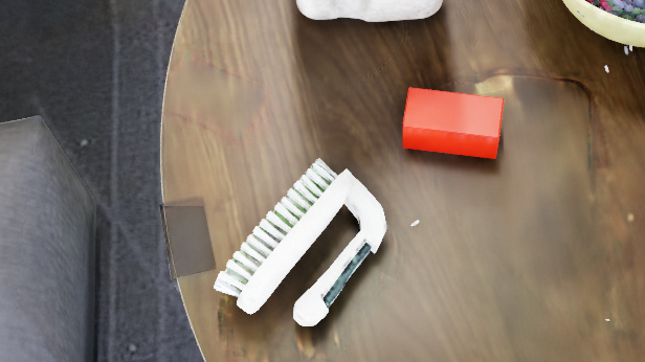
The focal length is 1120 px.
1. Looking at this photo, what's the depth of the point at (364, 215)? Round it.
0.67 metres
2. How much farther from the camera is the point at (184, 348) than the point at (312, 304)? Round it.
1.14 metres
3. depth from camera for the red block @ (445, 113)
Round it.
0.69 metres
4. What distance separates the point at (57, 126) from the camera? Round it.
1.99 metres
5. I'd like the distance from the camera to the point at (358, 295). Round it.
0.67 metres
6. Estimate how far from the lens the point at (90, 65) is. Round it.
2.04 metres
7. Estimate, in the real 3D scene, the distance from the point at (358, 295) to the red block @ (445, 113). Round it.
0.12 metres
